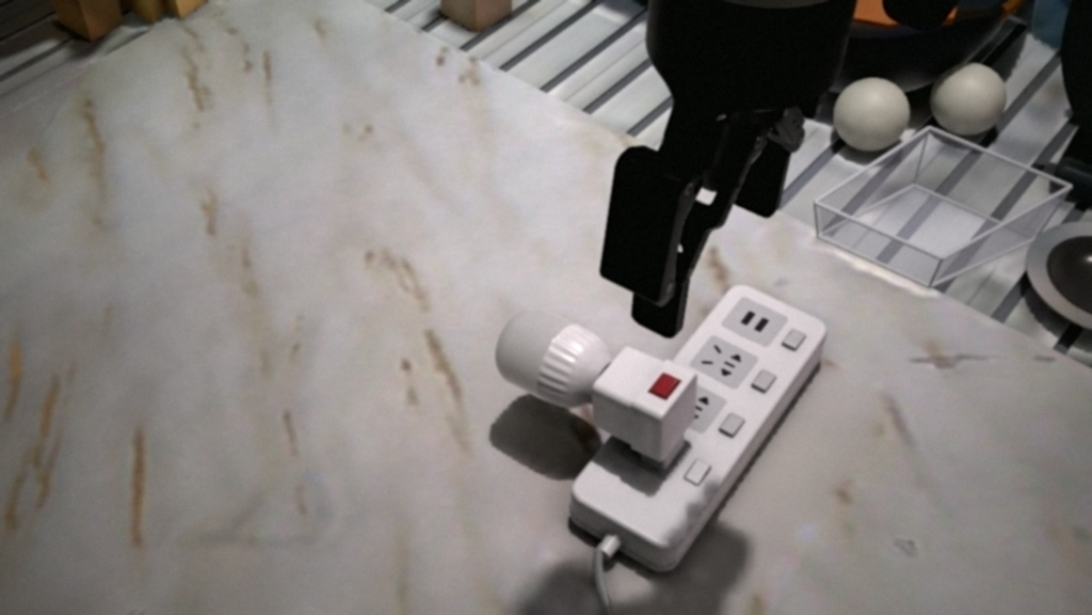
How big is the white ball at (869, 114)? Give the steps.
Physical span ≈ 5.7 cm
Opposite edges: (833, 114), (909, 114)
Span in pixels = 909 - 833 = 76 px
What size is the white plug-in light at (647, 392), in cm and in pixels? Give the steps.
Physical span ≈ 5.1 cm
Opposite edges: (625, 441), (663, 360)
Span in pixels = √((663 - 625)² + (441 - 360)²) = 89 px
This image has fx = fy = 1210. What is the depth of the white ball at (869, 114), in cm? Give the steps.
Depth = focal length · physical span / span in pixels = 1210 · 5.7 / 76 = 90.8 cm
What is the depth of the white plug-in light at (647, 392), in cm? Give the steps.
Depth = focal length · physical span / span in pixels = 1210 · 5.1 / 89 = 69.3 cm
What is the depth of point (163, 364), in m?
0.803
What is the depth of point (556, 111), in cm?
98.9
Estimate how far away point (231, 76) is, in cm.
101.6
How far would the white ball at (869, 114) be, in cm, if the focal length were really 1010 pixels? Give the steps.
Depth = focal length · physical span / span in pixels = 1010 · 5.7 / 76 = 75.8 cm
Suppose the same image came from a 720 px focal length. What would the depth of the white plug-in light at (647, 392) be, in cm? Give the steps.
Depth = focal length · physical span / span in pixels = 720 · 5.1 / 89 = 41.3 cm
